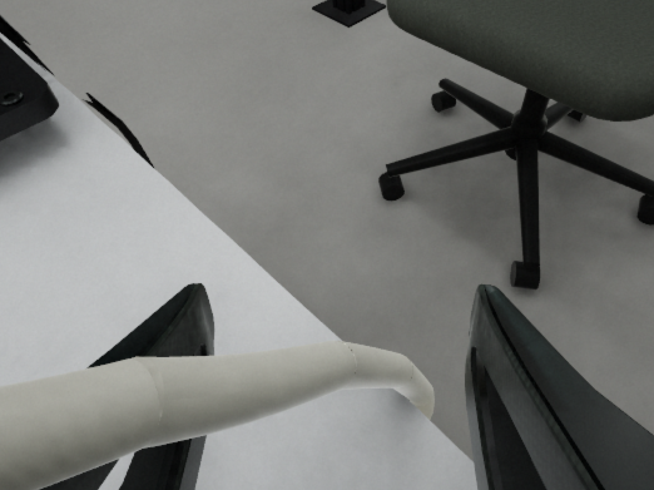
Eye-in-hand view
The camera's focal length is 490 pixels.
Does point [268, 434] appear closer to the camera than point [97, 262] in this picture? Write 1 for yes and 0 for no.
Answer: 1
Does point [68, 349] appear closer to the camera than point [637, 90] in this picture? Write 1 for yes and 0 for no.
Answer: 1
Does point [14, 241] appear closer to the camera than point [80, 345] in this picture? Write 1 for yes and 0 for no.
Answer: 0
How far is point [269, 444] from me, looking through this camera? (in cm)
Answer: Depth: 14.7 centimeters.
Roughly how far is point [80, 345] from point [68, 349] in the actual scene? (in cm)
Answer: My estimate is 0.4 centimeters.
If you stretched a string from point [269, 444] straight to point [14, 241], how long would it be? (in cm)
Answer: About 13.2 centimeters.
